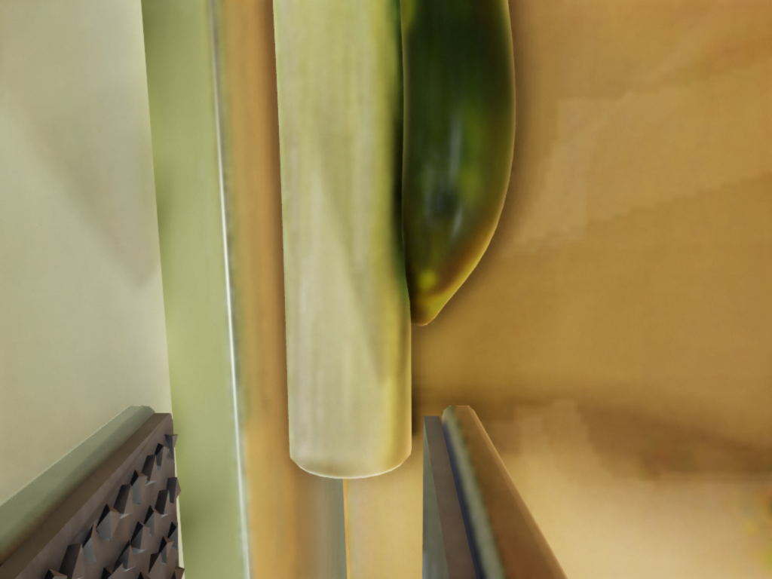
In the image from the wrist camera, what shift lines the gripper up on the dark green chilli (cm)? Positive means right and up. -> (1.9, 5.8)
How far would the fingers have to move in a straight line to touch the spot at [197, 144] (cm)? -> 6.3
distance gripper fingertips→the spot at [676, 257] (cm)? -> 6.2
How far is the dark green chilli beyond where the jaws currently end, along the gripper axis (cm)? -> 1.6
